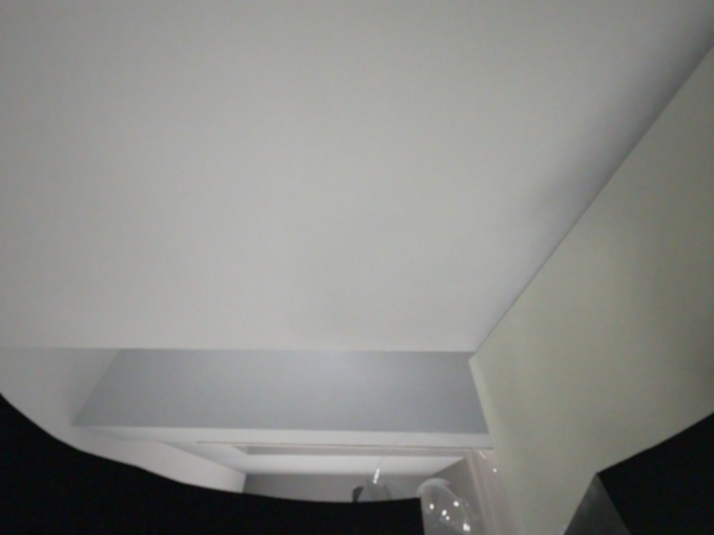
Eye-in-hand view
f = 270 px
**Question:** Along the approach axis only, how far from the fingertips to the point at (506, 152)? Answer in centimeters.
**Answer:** 27.1

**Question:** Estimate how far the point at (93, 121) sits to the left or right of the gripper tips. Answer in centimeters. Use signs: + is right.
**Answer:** -30.5

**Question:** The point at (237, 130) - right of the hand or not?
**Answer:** no

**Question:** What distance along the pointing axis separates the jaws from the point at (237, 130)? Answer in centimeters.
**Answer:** 25.8

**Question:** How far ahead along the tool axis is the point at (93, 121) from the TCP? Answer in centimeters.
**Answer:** 25.4

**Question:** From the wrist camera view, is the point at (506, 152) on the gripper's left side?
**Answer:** no

